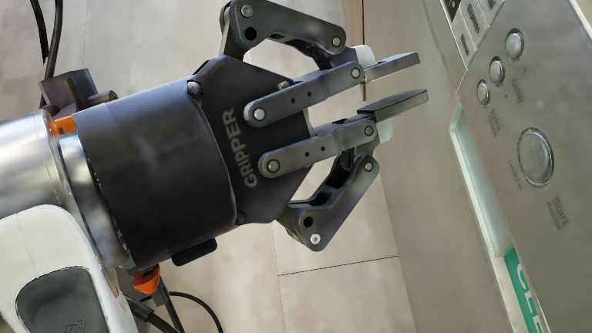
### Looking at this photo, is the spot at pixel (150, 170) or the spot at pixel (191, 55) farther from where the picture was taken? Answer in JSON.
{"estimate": "spot at pixel (191, 55)"}

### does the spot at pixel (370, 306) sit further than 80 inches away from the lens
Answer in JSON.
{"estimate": false}

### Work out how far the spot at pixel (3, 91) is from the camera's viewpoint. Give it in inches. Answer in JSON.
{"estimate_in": 49.6}

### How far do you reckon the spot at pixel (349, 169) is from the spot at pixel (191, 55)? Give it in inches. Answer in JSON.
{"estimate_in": 41.4}

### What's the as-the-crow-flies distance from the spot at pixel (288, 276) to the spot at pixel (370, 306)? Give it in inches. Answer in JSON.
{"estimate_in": 6.7}

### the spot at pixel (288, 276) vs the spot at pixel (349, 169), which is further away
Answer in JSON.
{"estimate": "spot at pixel (288, 276)"}

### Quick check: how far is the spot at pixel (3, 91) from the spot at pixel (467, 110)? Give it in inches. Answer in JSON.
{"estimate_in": 53.4}

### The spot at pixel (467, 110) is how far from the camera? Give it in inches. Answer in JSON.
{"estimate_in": 9.3}

